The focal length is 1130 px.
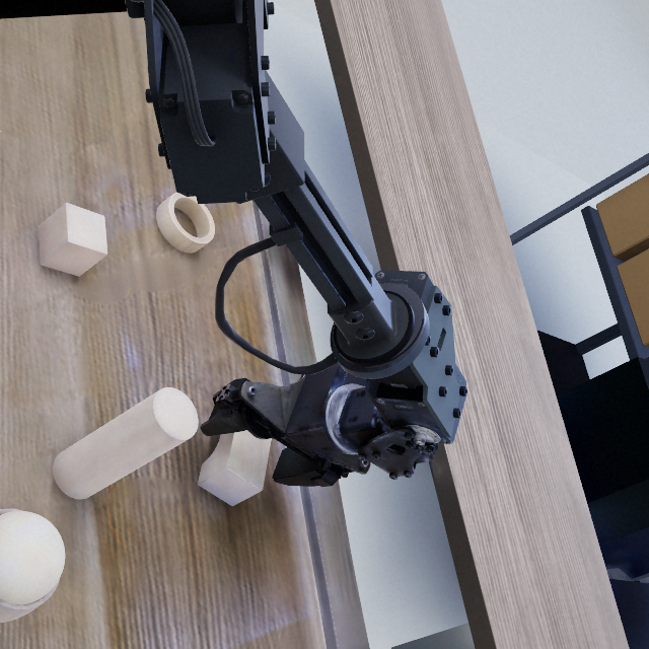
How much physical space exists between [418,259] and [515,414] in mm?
122

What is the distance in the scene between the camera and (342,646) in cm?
71.8

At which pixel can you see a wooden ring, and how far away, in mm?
[203, 226], 806 mm

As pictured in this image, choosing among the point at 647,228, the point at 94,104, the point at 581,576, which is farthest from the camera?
the point at 647,228

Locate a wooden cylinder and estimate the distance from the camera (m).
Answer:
[103,449], 0.599 m

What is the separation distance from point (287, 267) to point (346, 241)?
38.1 centimetres

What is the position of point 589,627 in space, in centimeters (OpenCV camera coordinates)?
(16.4, 18.7, 69.9)

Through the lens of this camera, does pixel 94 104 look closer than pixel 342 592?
No

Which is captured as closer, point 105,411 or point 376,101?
point 105,411

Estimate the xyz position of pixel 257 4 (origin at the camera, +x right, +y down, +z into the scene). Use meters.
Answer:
(-0.021, -0.099, 0.349)

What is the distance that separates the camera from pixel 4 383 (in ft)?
2.067

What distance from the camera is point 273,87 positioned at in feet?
1.376

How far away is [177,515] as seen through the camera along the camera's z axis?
679 millimetres

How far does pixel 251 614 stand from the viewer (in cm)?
68.7

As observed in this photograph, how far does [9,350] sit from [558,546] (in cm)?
35.7

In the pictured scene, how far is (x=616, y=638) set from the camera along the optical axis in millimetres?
716

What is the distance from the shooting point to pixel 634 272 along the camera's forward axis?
2088 mm

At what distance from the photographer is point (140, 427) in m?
0.581

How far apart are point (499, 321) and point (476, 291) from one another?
0.028 meters
